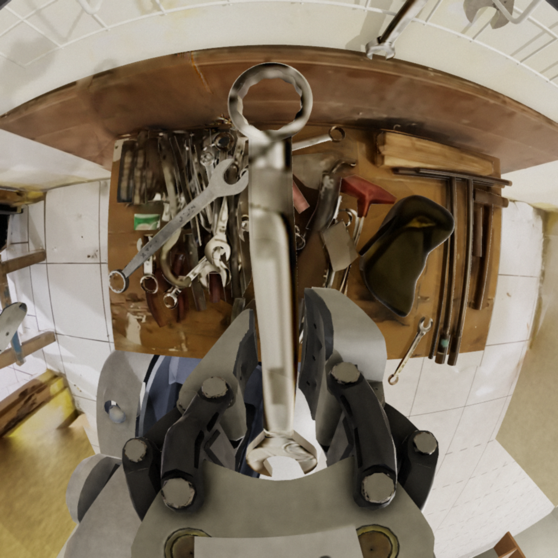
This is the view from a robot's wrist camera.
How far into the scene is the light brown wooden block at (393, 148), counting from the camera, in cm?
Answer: 32.2 cm
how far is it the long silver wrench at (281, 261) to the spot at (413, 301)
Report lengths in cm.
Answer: 35.9 cm
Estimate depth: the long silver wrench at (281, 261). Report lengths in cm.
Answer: 10.6 cm
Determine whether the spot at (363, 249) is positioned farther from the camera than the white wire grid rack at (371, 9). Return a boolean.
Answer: true
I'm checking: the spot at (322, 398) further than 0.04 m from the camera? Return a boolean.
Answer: true
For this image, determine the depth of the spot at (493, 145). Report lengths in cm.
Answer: 35.6 cm
